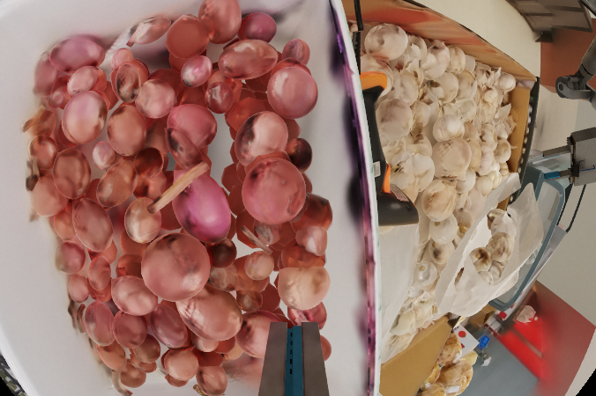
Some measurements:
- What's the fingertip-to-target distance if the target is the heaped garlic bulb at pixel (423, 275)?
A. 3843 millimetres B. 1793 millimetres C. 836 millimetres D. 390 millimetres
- D
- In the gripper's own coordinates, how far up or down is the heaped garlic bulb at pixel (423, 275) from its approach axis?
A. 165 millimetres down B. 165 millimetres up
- A
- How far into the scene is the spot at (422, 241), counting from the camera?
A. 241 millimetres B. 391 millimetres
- B
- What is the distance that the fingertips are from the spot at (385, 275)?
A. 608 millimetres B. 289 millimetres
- B
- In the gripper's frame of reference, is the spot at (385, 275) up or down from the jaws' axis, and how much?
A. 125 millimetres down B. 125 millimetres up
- A
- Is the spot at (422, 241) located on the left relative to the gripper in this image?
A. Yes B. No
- B
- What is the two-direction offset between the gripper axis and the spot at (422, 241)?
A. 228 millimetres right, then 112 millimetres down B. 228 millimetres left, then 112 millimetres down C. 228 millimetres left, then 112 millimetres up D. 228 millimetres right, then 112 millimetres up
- A
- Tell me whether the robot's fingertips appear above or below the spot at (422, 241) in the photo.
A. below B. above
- A
